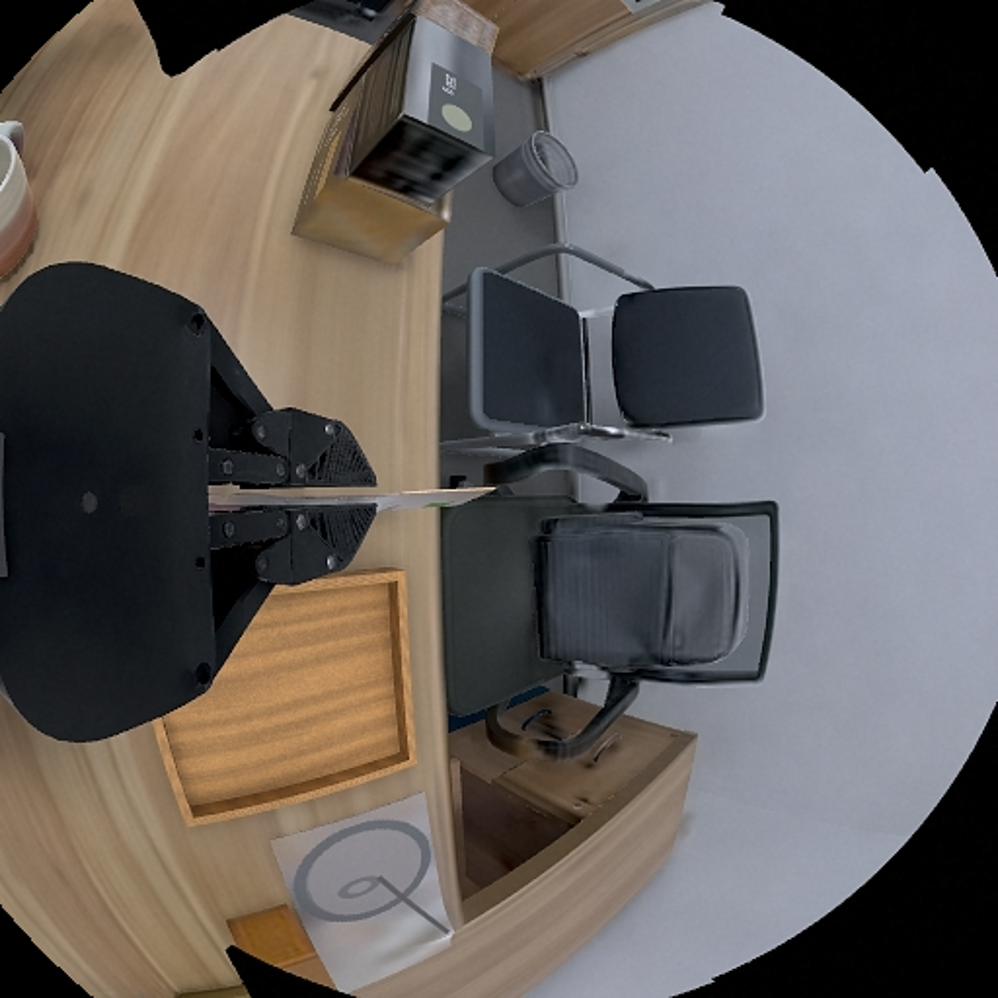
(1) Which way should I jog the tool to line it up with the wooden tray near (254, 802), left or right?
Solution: left
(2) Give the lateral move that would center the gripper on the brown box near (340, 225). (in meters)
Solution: left: 0.075 m
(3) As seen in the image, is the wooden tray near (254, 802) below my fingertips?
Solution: yes
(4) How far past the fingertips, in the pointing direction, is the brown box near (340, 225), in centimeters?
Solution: ~9.7 cm
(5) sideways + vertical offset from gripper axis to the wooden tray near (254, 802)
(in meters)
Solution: left: 0.135 m and down: 0.239 m
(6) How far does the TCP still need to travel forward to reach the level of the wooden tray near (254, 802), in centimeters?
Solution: ~4.1 cm
